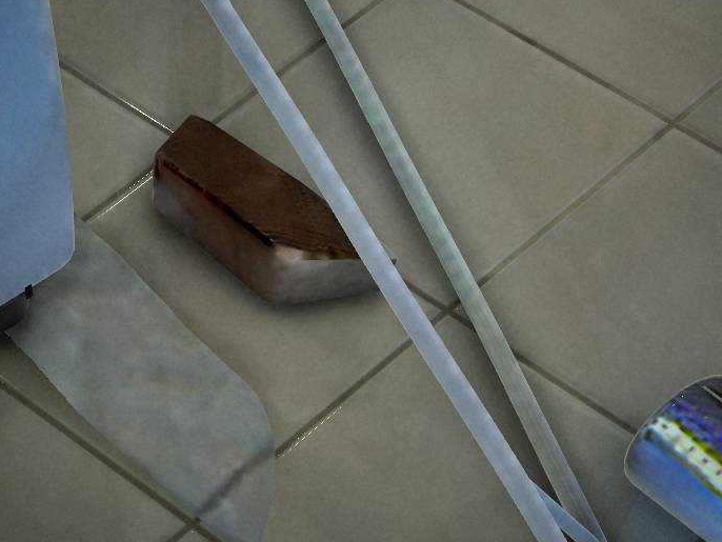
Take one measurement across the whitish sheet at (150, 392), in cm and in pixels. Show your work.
Real size ≈ 4.2 cm
Edges: (105, 437), (202, 342)
Size in pixels = √((202 - 105)² + (437 - 342)²) = 136 px
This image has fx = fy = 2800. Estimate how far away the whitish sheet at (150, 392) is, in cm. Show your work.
Distance = focal length × real size / size in pixels = 2800 × 4.2 / 136 = 86.5 cm
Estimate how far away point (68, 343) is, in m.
0.836
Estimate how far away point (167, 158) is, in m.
0.863
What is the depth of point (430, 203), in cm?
87.5
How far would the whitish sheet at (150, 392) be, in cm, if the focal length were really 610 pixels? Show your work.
Distance = focal length × real size / size in pixels = 610 × 4.2 / 136 = 18.8 cm
